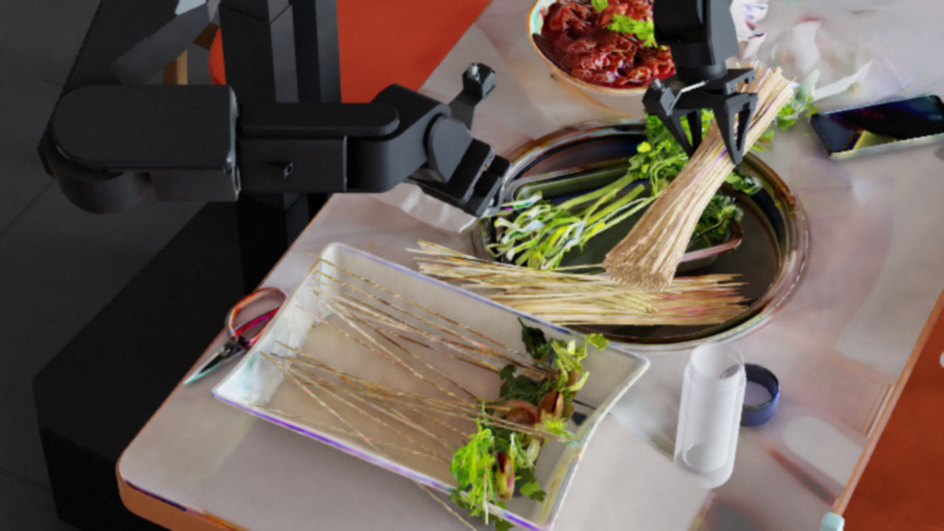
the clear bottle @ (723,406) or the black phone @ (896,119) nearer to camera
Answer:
The clear bottle.
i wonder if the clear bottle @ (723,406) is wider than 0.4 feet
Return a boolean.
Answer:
False
